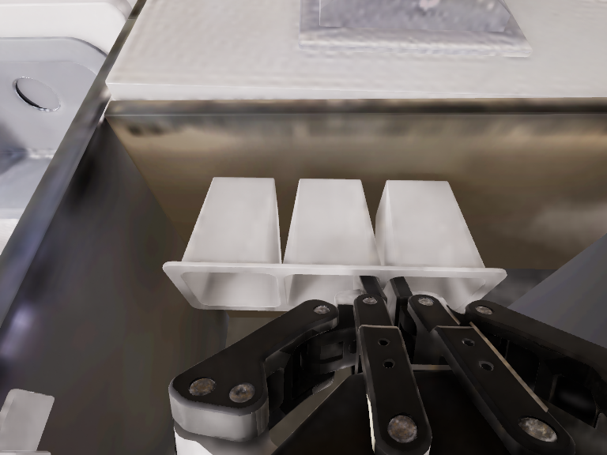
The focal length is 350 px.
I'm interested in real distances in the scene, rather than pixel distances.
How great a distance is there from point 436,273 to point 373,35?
0.116m

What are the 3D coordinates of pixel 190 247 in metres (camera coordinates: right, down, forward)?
(-0.047, 0.008, 0.148)

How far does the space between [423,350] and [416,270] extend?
3.5 cm

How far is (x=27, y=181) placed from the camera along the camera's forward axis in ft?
1.195

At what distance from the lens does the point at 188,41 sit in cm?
16.9

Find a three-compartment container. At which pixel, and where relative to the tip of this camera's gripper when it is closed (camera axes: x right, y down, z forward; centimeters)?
(446, 261), offset (2.5, -1.1, -2.6)

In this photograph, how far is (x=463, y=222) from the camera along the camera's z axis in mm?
157

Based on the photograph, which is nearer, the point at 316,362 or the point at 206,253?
the point at 316,362

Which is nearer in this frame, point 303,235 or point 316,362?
point 316,362

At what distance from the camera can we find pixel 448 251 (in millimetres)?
146

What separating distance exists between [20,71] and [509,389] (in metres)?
0.395

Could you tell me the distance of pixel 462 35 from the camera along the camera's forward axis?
17.1 centimetres

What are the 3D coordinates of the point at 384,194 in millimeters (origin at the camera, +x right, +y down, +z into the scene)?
(40, -16, 174)

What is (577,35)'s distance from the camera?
17.9 cm

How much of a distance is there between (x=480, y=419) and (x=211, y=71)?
0.159 m

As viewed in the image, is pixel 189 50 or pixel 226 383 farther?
pixel 189 50

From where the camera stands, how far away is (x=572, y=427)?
74 mm

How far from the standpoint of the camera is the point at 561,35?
0.179m
